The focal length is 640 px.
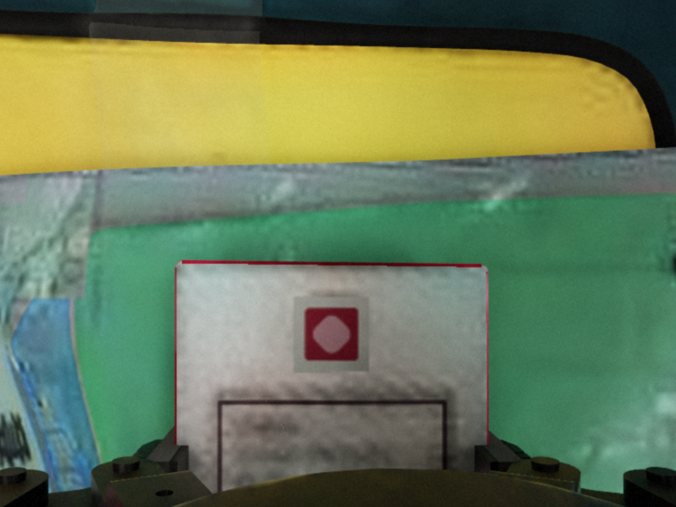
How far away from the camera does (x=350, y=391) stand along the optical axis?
135 millimetres

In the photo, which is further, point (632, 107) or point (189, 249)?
point (632, 107)

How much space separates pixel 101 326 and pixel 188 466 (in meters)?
0.052

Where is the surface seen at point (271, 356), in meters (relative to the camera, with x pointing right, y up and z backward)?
(-0.014, -0.022, -0.134)

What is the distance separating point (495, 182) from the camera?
0.190 meters

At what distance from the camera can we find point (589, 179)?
0.629 ft

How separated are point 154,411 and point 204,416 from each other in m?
0.040

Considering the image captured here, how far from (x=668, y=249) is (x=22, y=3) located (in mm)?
207

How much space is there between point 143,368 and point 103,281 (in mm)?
26

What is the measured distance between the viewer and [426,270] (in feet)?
0.448

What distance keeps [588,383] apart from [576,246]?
0.128ft

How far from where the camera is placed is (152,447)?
0.145 m

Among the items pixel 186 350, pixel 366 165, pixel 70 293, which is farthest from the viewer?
pixel 366 165

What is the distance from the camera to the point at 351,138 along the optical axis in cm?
19.5

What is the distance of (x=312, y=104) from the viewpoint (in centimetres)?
19.5

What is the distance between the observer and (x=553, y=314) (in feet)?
0.597

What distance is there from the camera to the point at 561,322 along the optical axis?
18.2 cm

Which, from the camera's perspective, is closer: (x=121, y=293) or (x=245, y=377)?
(x=245, y=377)

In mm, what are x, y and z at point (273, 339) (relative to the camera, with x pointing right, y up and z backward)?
(-14, -18, -134)

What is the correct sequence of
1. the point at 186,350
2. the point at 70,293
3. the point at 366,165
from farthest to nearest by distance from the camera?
the point at 366,165
the point at 70,293
the point at 186,350

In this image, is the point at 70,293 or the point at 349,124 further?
the point at 349,124

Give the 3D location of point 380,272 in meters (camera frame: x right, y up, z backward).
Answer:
(0.009, -0.004, -0.136)

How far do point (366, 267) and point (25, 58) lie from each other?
13.0 cm
